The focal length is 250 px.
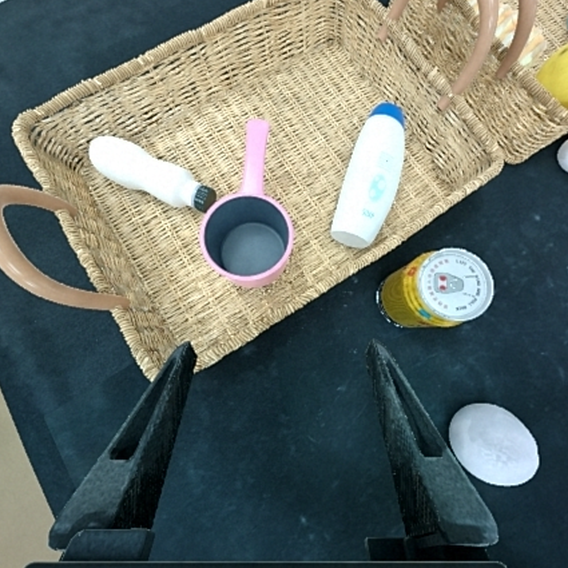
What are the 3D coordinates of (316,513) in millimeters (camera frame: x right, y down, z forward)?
(32, 225, 226)

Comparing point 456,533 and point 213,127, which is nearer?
point 456,533

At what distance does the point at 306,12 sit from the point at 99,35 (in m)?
0.275

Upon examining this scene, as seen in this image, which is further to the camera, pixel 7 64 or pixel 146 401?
pixel 7 64

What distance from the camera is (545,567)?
21.6 cm

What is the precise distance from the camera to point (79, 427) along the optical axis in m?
0.242

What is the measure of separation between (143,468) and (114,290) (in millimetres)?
185

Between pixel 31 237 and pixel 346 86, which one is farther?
pixel 346 86

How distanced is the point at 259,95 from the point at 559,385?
47.7cm

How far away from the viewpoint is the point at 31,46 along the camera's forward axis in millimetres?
343

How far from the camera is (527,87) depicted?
0.846 feet

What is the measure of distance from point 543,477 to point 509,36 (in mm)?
479

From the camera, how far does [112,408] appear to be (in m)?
0.246

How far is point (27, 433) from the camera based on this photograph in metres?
0.241

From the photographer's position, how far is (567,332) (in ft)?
0.871

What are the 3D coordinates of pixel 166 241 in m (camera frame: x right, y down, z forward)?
(-0.130, -0.046, 0.278)

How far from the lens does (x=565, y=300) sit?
0.273 m
